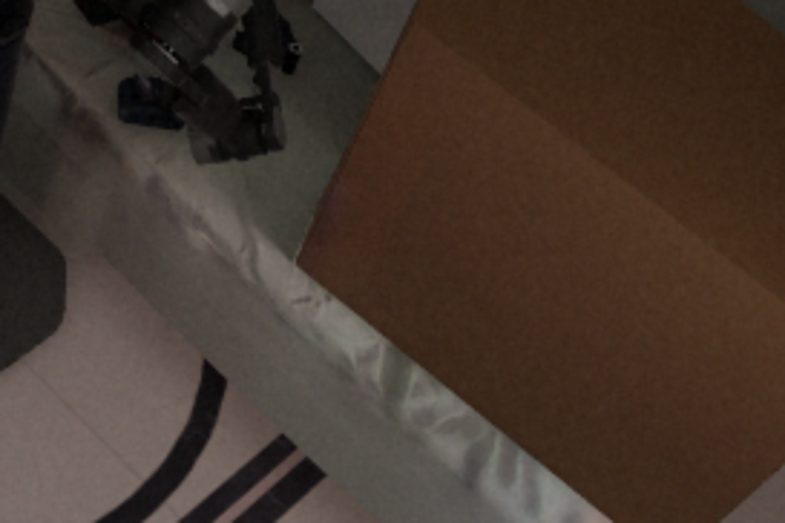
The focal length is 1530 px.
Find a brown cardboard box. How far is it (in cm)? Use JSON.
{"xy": [567, 90], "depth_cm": 221.4}
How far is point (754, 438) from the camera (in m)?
2.26
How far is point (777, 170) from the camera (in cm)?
224.5
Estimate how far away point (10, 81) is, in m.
2.51
